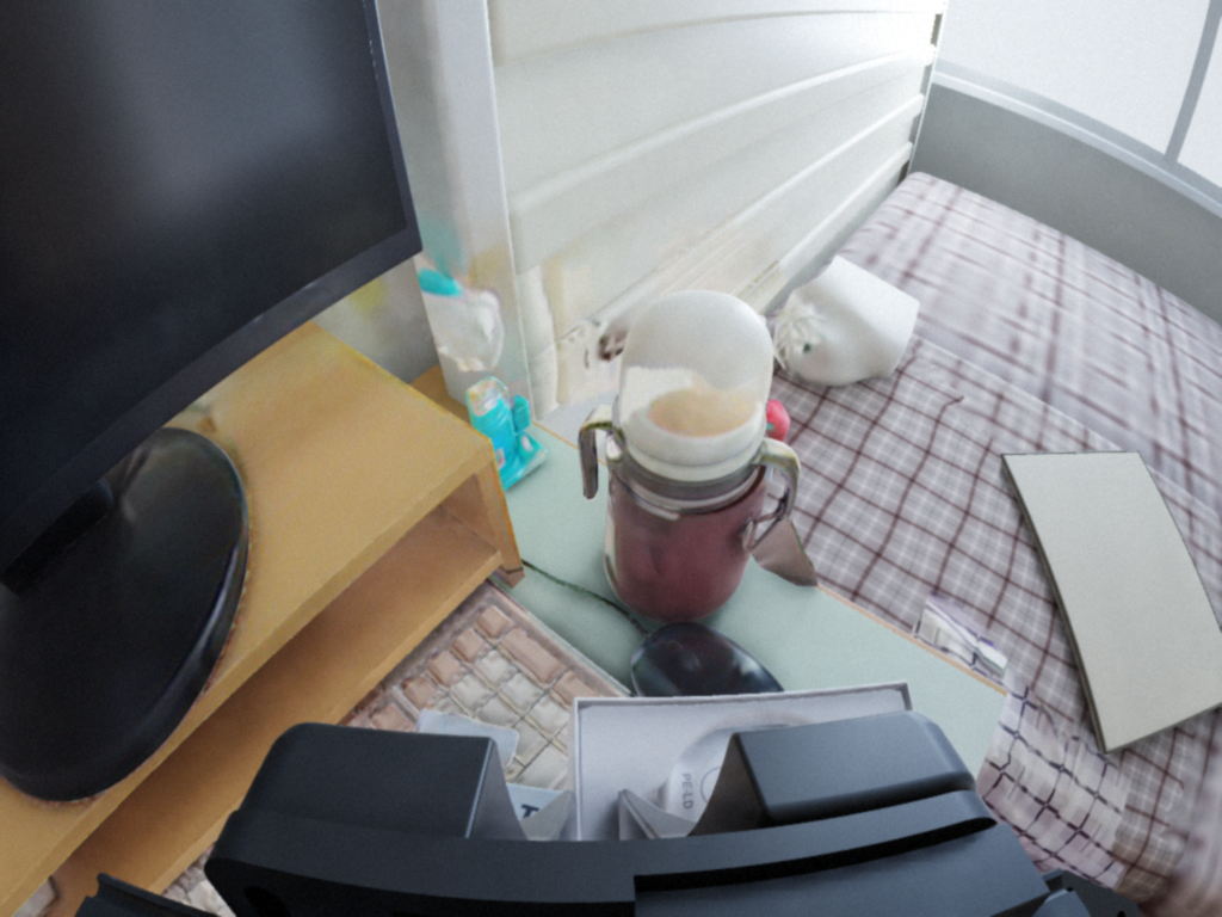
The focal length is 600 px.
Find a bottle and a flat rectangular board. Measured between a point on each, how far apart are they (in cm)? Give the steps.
Bottle: at (648, 528), depth ≈ 27.9 cm
Flat rectangular board: at (1131, 617), depth ≈ 50.7 cm
Gap in the image plane ≈ 62.1 cm
Depth gap = 50.7 - 27.9 = 22.8 cm
Distance = √(gap in the image plane² + depth gap²) = √(62.1² + 22.8²) = 66.2 cm
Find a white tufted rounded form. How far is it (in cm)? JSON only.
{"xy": [874, 332], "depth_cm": 72.7}
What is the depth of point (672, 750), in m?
0.149
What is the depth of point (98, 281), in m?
0.155
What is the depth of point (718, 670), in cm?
29.4
